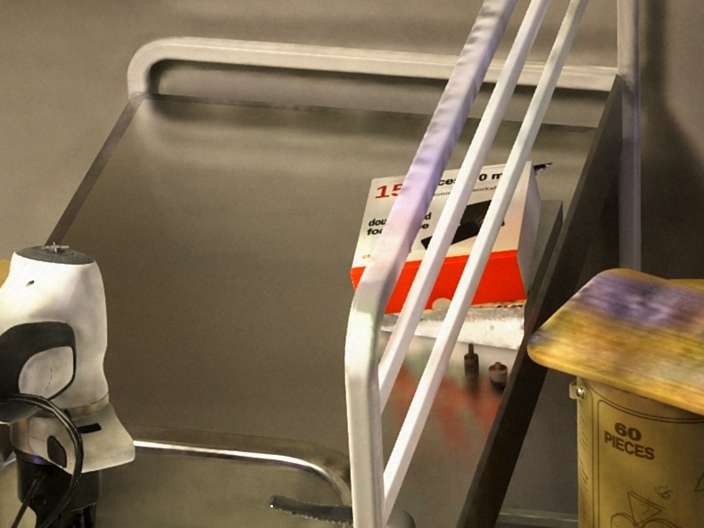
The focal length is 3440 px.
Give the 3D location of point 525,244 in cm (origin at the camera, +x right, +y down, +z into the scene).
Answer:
(16.5, -1.8, 328.3)

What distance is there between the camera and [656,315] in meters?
2.78

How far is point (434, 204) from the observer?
3.34 meters

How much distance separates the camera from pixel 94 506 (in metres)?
3.12

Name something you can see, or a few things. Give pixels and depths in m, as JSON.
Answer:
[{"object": "yellow purple rectangular slab", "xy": [626, 345], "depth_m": 2.750}, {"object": "tap lever", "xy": [345, 515], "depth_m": 2.897}]

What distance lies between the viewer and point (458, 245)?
3.27m

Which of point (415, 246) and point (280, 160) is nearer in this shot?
point (415, 246)

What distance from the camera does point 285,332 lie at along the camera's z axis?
3331mm

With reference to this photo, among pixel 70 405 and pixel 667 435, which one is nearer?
pixel 667 435

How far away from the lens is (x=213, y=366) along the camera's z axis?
10.785 ft

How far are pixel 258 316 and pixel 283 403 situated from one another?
6.11 inches

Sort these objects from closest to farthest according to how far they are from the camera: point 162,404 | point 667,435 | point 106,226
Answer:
point 667,435, point 162,404, point 106,226

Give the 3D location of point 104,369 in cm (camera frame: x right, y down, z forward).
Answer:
(-23.7, 10.1, 329.1)

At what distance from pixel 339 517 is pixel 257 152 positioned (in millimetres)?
807

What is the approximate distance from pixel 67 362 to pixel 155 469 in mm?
279

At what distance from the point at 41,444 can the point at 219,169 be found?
26.61 inches

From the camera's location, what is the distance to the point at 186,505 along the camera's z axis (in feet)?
10.50

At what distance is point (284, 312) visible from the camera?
11.026 ft
